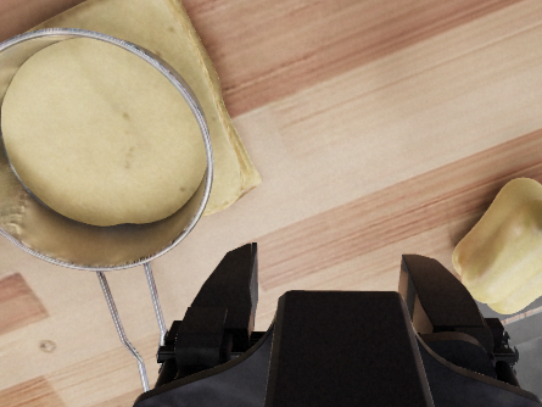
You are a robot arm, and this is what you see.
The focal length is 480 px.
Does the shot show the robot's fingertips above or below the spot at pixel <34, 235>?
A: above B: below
B

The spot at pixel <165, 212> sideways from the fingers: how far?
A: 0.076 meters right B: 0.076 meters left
B

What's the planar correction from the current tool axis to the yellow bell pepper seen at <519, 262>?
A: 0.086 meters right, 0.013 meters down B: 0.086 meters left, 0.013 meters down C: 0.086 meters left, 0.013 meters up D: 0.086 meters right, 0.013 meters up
A

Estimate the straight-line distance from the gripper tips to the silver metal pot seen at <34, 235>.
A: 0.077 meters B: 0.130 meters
B

